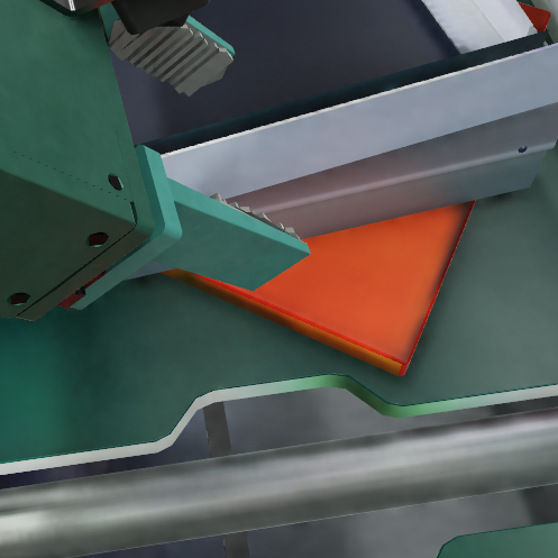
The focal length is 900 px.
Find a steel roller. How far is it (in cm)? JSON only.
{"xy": [526, 464], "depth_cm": 47.3}
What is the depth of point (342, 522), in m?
1.18
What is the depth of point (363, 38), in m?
0.49
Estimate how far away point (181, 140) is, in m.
0.39
